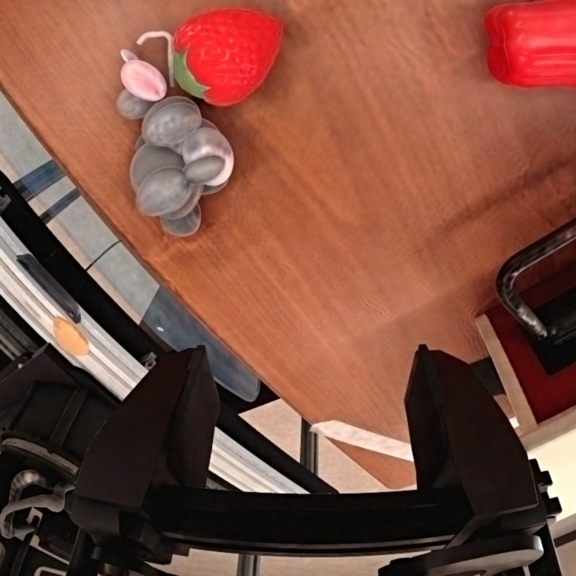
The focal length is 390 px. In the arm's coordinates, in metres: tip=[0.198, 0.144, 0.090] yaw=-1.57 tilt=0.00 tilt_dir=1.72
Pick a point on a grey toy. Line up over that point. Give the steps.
Grey toy: pixel (163, 184)
Spot straight below the gripper: (315, 206)
Offset right in the picture ≈ -0.058 m
Offset up in the picture ≈ 0.029 m
Picture right, in the arm's axes = (cos(yaw), sin(yaw)) = (cos(-1.57), sin(-1.57)) = (0.001, -1.000)
Picture up, in the arm's axes = (-sin(yaw), cos(yaw)) = (1.000, 0.001)
Move = offset right · picture right + offset up · picture up = -0.058 · (0.001, -1.000) + 0.029 · (1.000, 0.001) = (0.029, 0.058) m
New position = tip + move = (0.198, 0.144) + (0.029, 0.058) = (0.227, 0.202) m
Distance to move = √(0.029² + 0.058²) = 0.065 m
Lined up before the move (within 0.02 m)? 0.065 ≥ 0.02, so no
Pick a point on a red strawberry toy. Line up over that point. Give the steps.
Red strawberry toy: pixel (222, 56)
Spot straight below the gripper: (315, 206)
Offset right in the picture ≈ -0.031 m
Offset up in the picture ≈ 0.074 m
Picture right, in the arm's axes = (cos(yaw), sin(yaw)) = (cos(-1.57), sin(-1.57)) = (0.001, -1.000)
Picture up, in the arm's axes = (-sin(yaw), cos(yaw)) = (1.000, 0.001)
Move = offset right · picture right + offset up · picture up = -0.031 · (0.001, -1.000) + 0.074 · (1.000, 0.001) = (0.074, 0.031) m
New position = tip + move = (0.198, 0.144) + (0.074, 0.031) = (0.272, 0.175) m
Distance to move = √(0.074² + 0.031²) = 0.080 m
Lined up before the move (within 0.02 m)? 0.080 ≥ 0.02, so no
